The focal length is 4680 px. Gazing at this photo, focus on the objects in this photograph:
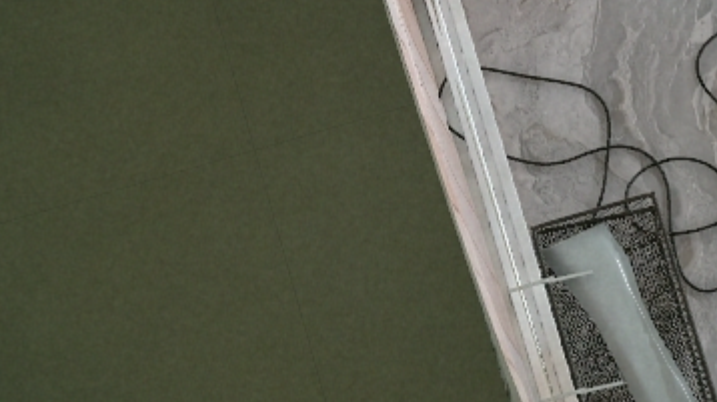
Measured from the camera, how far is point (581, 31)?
14.713 ft

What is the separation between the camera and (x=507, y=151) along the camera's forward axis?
14.595ft

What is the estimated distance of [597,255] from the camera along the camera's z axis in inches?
157.78

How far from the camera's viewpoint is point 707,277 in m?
4.38

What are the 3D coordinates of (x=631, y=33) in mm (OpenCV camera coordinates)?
(262, -161, 4478)

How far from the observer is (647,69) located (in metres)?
4.46

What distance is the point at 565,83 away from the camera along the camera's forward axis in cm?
446.2

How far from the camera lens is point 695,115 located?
4441mm

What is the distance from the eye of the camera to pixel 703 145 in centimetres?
442.9

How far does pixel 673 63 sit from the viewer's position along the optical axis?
4.46 meters

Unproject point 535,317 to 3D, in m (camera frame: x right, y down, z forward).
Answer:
(0.151, 0.099, 3.988)
